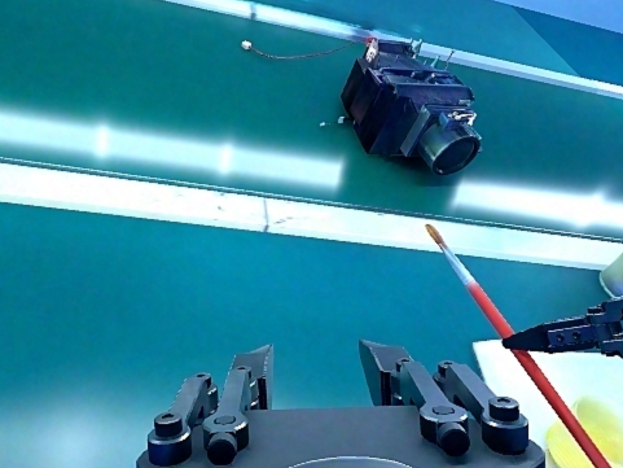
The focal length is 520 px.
[INFO] which farther the point at (264, 35) or the black projector housing seen at (395, 116): the point at (264, 35)
[INFO] line length the point at (557, 441) to the point at (334, 126): 18 in
[INFO] the point at (159, 183) depth value: 22 in
[INFO] the point at (557, 441) distance from viewpoint: 18 in
[INFO] the point at (219, 47)–the black projector housing seen at (395, 116) distance: 13 in
[INFO] the point at (220, 109) distance from the point at (159, 183): 7 in
[INFO] range to the point at (219, 47): 32 in
